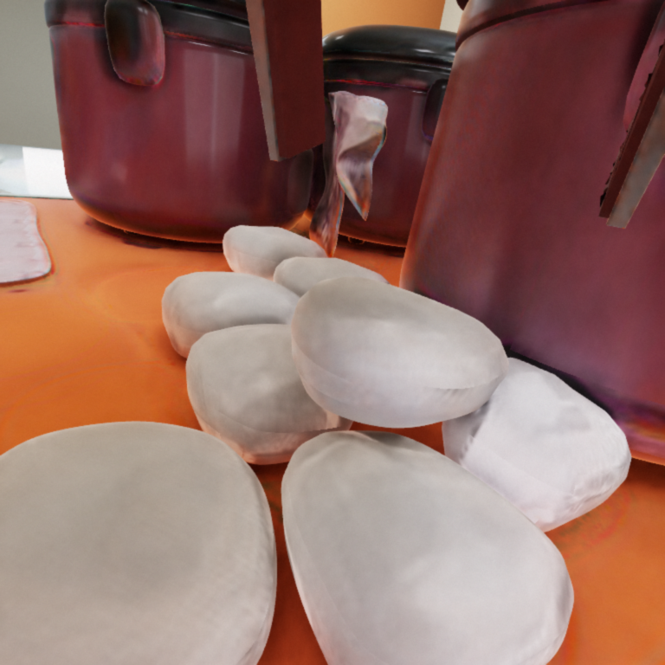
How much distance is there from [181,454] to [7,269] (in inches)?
11.29

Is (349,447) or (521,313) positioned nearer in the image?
(349,447)

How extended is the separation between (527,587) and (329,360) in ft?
0.244

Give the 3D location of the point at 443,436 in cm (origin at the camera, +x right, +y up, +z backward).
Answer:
(4.3, -4.0, -15.9)

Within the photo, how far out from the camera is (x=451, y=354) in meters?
0.129

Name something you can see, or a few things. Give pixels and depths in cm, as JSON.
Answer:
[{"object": "crumpled packet", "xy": [353, 162], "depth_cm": 36.9}]

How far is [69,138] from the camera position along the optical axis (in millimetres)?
393

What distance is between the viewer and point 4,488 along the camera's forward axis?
97mm

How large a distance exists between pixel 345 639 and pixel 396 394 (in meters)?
0.059

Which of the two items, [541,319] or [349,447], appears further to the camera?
[541,319]

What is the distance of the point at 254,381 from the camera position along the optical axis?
15.4cm

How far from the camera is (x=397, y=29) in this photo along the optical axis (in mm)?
427

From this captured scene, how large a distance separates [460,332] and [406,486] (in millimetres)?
54

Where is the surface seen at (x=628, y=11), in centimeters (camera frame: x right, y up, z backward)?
(9.9, 10.8, -13.9)

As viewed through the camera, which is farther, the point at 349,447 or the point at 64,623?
the point at 349,447

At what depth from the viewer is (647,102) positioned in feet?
0.246

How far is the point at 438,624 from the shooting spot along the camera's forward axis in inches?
3.46

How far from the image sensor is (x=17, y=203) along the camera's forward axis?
492 millimetres
